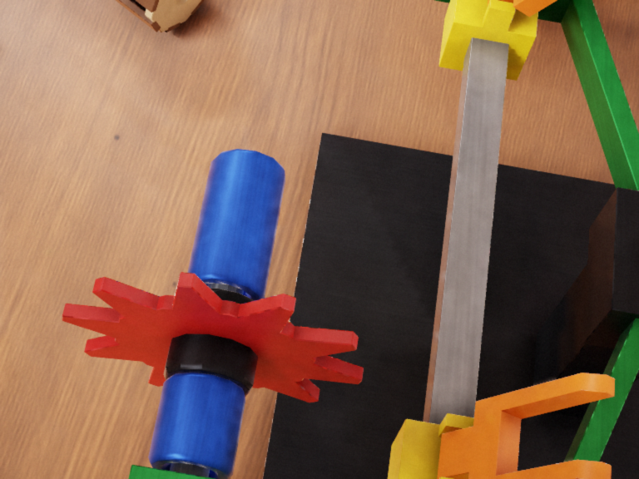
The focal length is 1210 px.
Query: Estimate the real-world distance between the wheel @ 233,324 and the surface at 261,82.
A. 0.106 m
B. 0.050 m
C. 0.224 m
Result: C.
Query: depth of the surface at 68,162
A. 1.022 m
B. 0.492 m
Result: B.
Query: The wheel @ 233,324: less than 0.1 m from camera?
A. Yes
B. No
Result: B.
Query: Depth reading at the surface at 426,434?
A. 0.556 m
B. 0.314 m
Result: B.
Query: Of the two, the short spacer @ 185,436 and the surface at 261,82, which is closest to the camera?
A. the short spacer @ 185,436
B. the surface at 261,82
Result: A.
Query: How far from the camera would you say the surface at 539,79 is?
A. 0.956 m
B. 0.532 m
C. 0.296 m
D. 0.165 m
Result: B.
